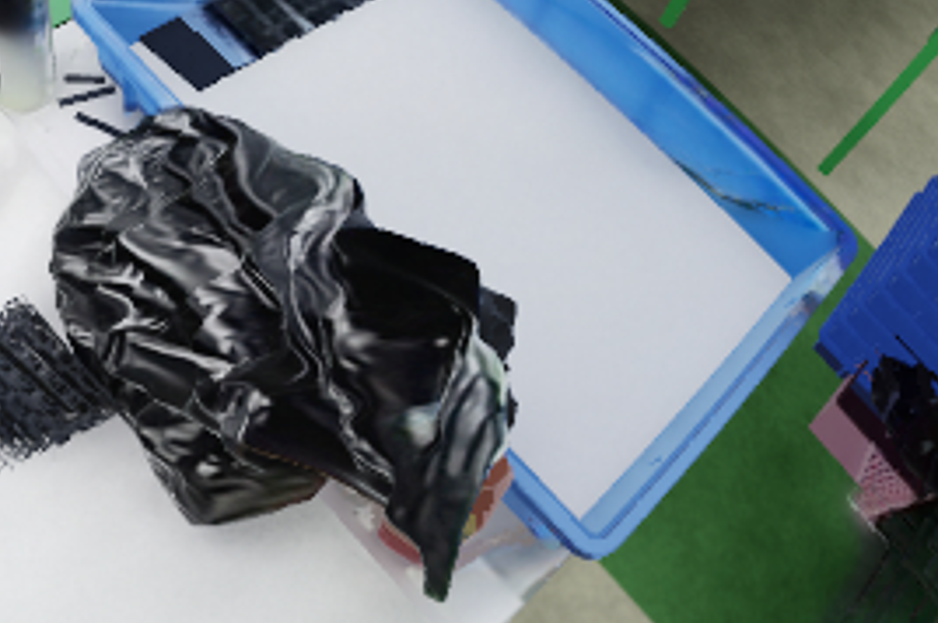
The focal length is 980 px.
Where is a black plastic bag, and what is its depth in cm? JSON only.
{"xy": [341, 344], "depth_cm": 49.4}
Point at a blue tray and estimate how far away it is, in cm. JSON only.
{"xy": [519, 96], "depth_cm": 83.4}
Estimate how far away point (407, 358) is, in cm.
50.0
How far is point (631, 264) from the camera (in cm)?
76.4
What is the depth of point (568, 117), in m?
0.832
